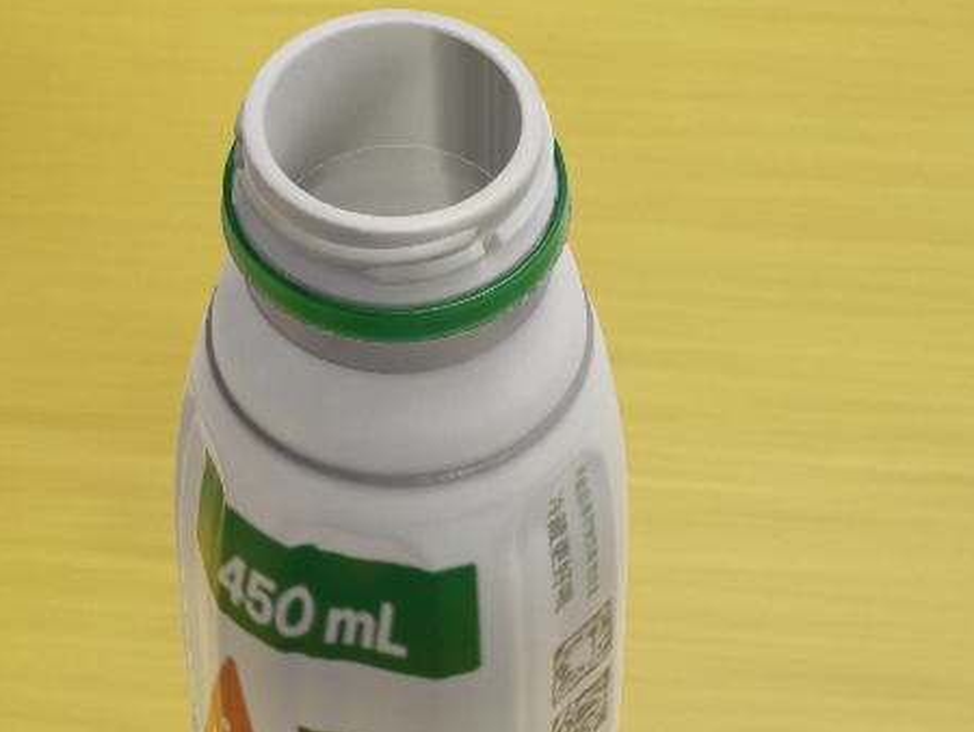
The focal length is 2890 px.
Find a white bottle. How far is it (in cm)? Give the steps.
Pixel: (358, 700)
Endpoints: (175, 538), (627, 538)
Size in the image = 627 - 175 = 452 px
True size ~ 6.2 cm
Distance from the camera = focal length * true size / size in the image = 2890 * 6.2 / 452 = 39.6 cm
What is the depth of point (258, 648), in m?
0.38
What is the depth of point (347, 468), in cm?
35.2
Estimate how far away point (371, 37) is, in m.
0.34
